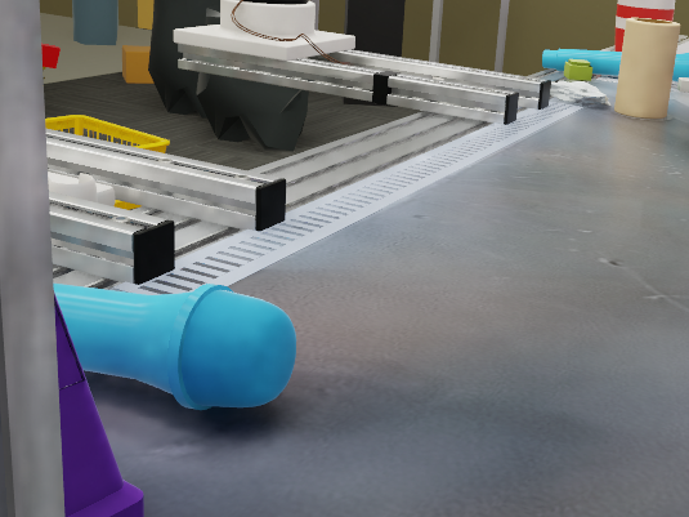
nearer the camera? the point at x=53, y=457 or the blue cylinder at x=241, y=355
point at x=53, y=457
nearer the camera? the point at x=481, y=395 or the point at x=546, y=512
point at x=546, y=512
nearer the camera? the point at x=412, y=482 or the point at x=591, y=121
point at x=412, y=482
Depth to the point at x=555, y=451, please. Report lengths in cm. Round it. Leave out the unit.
38
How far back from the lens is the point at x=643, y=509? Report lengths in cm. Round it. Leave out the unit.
35
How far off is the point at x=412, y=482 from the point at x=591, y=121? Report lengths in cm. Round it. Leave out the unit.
73
